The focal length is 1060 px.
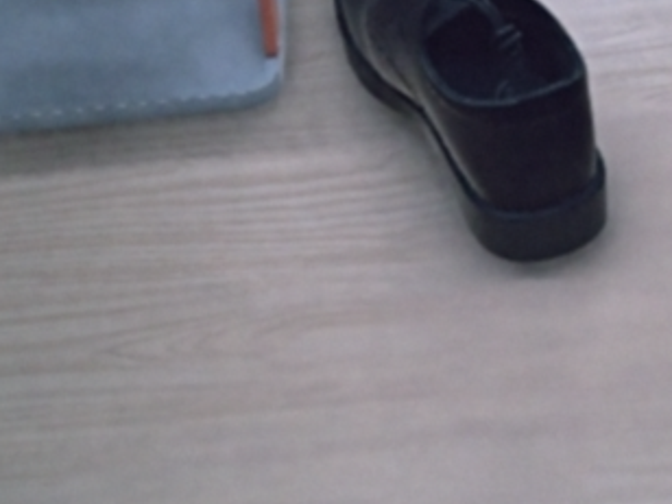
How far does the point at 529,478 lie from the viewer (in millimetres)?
483

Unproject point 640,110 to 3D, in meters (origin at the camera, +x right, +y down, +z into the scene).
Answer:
(0.182, -0.086, 0.622)

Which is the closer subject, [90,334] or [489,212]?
[489,212]

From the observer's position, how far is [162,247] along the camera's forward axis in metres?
0.615

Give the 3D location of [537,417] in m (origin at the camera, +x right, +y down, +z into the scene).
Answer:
(0.097, 0.080, 0.502)

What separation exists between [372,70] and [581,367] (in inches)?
9.55

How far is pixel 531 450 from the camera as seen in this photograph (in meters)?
0.492

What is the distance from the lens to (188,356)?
1.846 feet

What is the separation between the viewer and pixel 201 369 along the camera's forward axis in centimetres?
55.6

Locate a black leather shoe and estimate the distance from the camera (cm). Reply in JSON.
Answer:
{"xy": [520, 195], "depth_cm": 52.8}

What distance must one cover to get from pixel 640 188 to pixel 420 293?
0.461 ft

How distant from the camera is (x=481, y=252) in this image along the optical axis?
57.3 cm

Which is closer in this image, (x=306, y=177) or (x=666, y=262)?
(x=666, y=262)

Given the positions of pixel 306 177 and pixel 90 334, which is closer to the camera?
pixel 90 334

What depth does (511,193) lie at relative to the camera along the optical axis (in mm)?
529

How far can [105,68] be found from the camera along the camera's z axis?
0.708 m

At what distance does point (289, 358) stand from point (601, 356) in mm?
159

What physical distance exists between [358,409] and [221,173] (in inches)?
7.50
